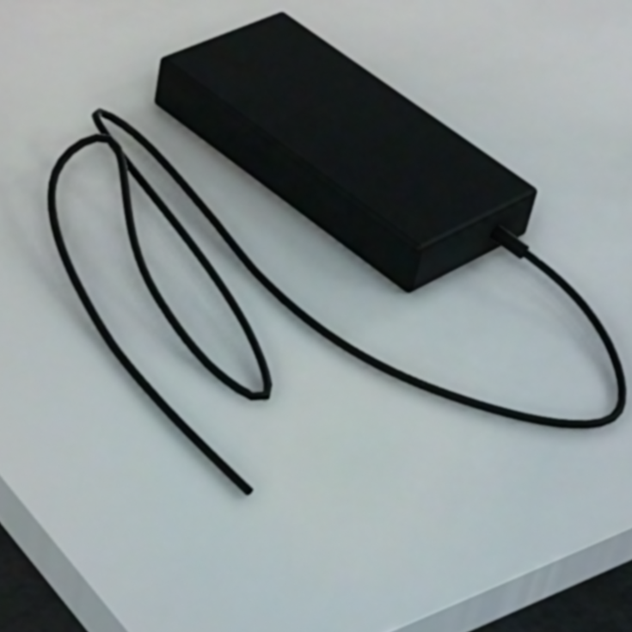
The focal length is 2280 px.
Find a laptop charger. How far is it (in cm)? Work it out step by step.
Pixel: (334, 108)
Edges: (192, 45), (489, 252)
Size in the image = sqrt((489 - 192)^2 + (252 - 45)^2) = 362 px
True size: about 19.1 cm
Distance = focal length * true size / size in the image = 2280 * 19.1 / 362 = 120.3 cm
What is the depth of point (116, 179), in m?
1.125
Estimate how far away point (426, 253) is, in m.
1.084
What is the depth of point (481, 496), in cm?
100.2
